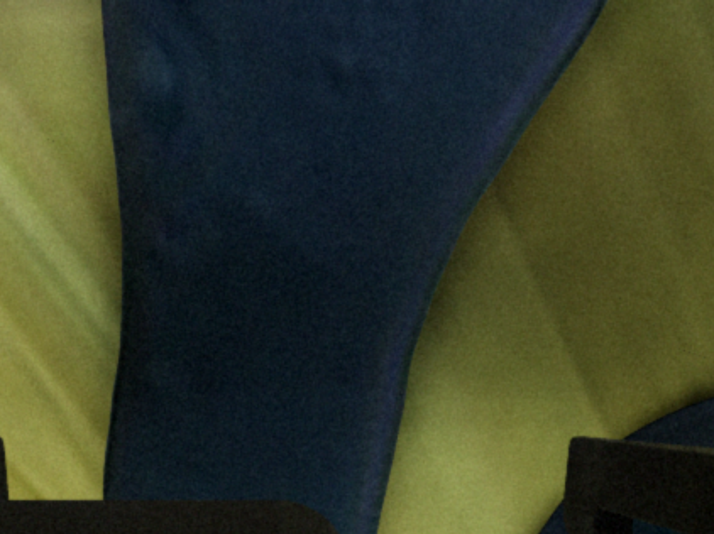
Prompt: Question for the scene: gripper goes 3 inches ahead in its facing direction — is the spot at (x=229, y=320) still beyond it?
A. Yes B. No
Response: B

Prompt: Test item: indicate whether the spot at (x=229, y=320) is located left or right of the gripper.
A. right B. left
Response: B

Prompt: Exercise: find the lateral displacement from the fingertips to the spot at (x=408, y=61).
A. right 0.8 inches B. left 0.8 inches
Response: A

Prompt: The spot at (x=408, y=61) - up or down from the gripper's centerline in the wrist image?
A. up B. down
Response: A

